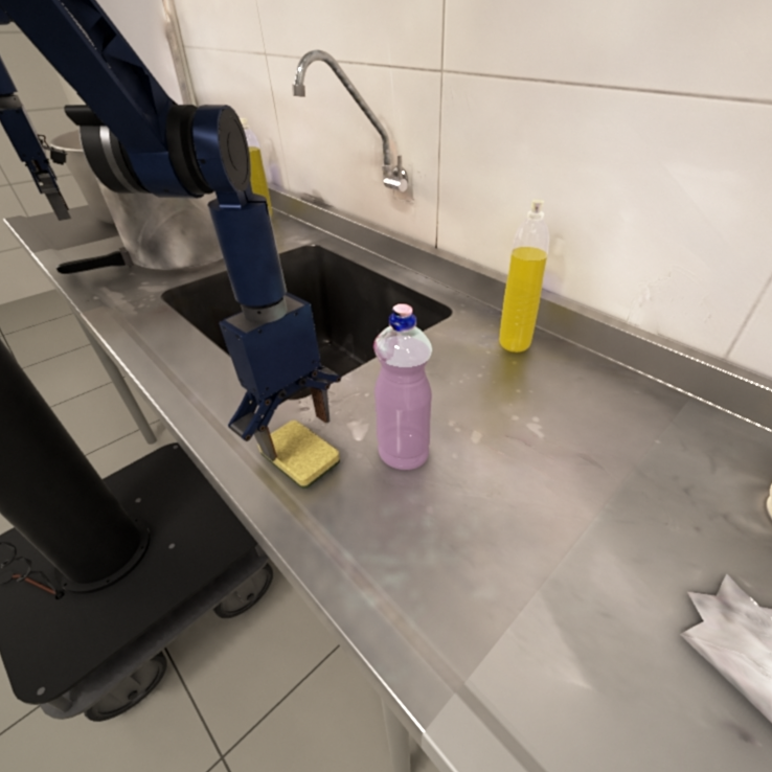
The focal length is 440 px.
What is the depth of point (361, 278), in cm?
106.7
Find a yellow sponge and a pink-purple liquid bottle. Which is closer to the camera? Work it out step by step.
Yellow sponge: pixel (300, 461), depth ≈ 55.1 cm
Pink-purple liquid bottle: pixel (396, 407), depth ≈ 49.6 cm
Comparison: 49.6 < 55.1
Closer to the camera: pink-purple liquid bottle
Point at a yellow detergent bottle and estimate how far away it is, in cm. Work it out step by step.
Location: (514, 333)
Edges: (514, 351), (534, 220)
Apparent size = √((534 - 514)² + (351 - 220)²) = 133 px
Actual size ≈ 21.6 cm
Distance = focal length × actual size / apparent size = 440 × 21.6 / 133 = 71.5 cm
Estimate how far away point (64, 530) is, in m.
0.866
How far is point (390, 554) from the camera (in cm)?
47.9
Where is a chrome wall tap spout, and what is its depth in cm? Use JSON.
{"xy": [307, 58], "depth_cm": 71.5}
